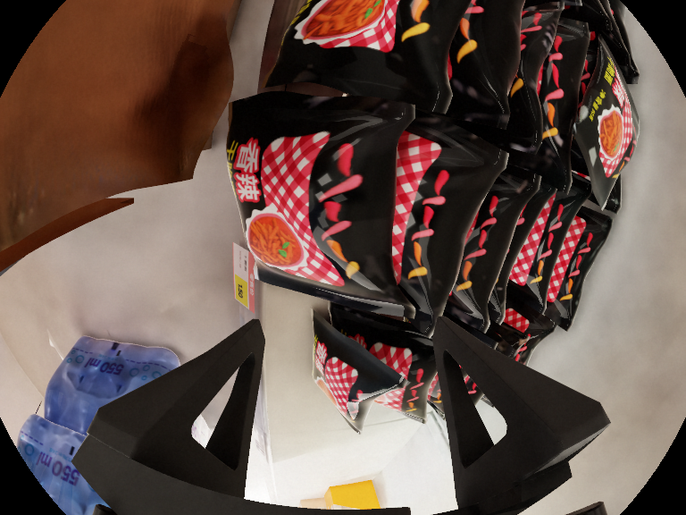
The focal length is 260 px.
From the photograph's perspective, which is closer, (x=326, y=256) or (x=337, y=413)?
(x=326, y=256)

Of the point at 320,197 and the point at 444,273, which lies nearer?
the point at 320,197

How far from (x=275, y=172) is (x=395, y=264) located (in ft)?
0.319

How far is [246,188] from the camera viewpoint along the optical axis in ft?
0.544

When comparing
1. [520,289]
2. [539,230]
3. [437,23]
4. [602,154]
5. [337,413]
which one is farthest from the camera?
[337,413]

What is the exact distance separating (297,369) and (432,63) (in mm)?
344

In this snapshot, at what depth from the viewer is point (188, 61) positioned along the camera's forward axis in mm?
68

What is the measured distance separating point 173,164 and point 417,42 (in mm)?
136

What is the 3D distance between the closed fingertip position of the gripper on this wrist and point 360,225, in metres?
0.063

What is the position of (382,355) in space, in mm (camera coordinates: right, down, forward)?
(40, 100, 251)

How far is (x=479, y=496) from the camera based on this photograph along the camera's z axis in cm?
4.9

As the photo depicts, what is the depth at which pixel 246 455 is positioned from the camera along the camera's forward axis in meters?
0.075

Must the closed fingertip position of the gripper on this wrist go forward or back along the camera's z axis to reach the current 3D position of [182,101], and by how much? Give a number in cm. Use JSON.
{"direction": "back", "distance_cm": 3.1}

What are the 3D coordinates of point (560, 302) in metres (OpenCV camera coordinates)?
(0.245, 0.051, 0.219)

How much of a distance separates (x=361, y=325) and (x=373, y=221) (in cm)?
14.9

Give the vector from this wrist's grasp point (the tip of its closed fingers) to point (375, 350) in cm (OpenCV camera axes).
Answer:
(3.1, 6.5, 14.7)

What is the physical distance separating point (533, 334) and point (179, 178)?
367mm

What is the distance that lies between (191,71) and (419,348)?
0.869ft

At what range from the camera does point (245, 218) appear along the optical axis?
183 mm

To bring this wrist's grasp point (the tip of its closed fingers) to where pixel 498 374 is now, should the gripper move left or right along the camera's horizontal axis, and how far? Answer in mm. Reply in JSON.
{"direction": "right", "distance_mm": 39}

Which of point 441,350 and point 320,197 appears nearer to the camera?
point 441,350

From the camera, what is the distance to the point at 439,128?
0.495ft

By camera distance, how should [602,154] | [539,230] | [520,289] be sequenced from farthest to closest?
[520,289] > [539,230] > [602,154]

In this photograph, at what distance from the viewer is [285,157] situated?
5.57 inches

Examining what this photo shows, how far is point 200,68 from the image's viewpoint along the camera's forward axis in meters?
0.073

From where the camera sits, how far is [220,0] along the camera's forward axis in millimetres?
61

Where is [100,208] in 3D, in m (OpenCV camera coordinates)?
(-0.105, -0.021, 0.076)
